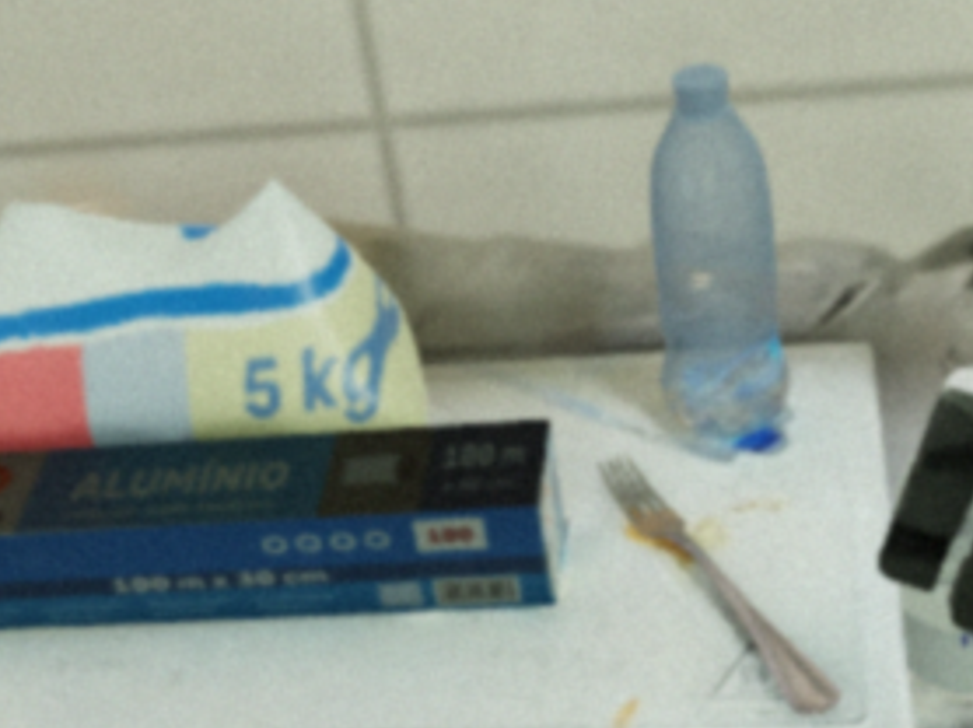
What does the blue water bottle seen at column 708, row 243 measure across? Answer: About 6.1 centimeters.
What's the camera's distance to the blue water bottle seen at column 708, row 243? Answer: 98.6 centimeters or so.
